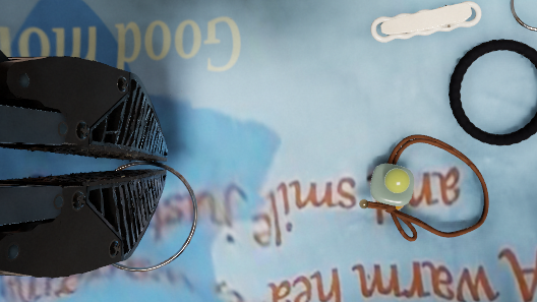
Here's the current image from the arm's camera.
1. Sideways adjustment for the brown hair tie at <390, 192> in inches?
Right 3.9 inches.
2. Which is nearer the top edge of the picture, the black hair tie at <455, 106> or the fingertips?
The black hair tie at <455, 106>.
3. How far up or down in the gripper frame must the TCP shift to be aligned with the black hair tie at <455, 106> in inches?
Up 1.2 inches.
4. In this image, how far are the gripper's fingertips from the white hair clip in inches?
5.8 inches.
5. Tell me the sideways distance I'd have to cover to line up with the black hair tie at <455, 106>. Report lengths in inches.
Right 5.3 inches.
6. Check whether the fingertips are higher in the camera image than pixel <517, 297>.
Yes.
